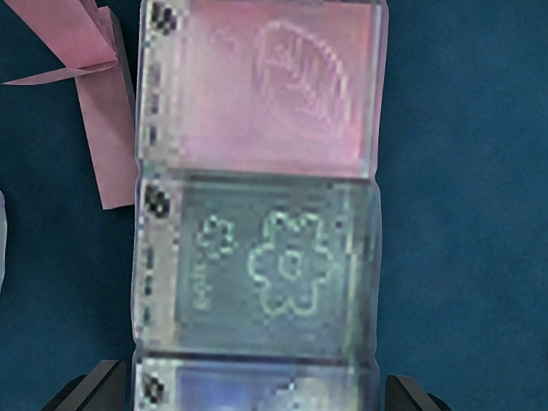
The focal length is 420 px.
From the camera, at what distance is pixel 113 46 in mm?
154

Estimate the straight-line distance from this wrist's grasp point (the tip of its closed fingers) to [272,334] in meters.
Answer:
0.030

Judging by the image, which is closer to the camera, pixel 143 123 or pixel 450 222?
pixel 143 123

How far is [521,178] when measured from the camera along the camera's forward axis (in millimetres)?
173

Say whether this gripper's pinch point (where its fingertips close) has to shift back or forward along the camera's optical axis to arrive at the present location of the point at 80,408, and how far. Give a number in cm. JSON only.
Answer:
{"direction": "back", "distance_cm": 4.2}

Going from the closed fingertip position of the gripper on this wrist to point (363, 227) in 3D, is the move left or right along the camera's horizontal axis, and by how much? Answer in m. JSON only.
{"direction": "right", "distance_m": 0.033}

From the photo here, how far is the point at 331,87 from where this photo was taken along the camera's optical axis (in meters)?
0.124

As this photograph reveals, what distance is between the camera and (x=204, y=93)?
122 mm

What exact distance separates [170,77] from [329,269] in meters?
0.074

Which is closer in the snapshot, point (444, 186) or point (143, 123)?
point (143, 123)

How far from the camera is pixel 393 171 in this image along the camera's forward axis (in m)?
0.172

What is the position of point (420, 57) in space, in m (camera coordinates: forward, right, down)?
(0.171, 0.058, -0.059)

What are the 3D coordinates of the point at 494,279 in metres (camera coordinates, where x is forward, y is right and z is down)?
(0.174, 0.088, 0.030)

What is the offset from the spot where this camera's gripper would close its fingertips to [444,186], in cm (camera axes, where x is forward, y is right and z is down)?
(3.0, 7.5, -7.0)

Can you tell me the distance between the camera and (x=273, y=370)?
0.125 metres

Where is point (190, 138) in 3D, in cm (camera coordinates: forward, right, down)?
(12.2, -2.5, -2.0)

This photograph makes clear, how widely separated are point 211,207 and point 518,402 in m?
0.150

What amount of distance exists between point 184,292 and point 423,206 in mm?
103

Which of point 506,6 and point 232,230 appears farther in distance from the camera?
point 506,6

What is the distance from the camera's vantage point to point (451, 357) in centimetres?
17.4

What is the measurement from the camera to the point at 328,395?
0.126 m

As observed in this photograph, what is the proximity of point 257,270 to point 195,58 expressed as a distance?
0.215 ft

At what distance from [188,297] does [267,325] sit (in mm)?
25

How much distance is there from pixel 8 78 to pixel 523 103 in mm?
209

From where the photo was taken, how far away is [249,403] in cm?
12.5
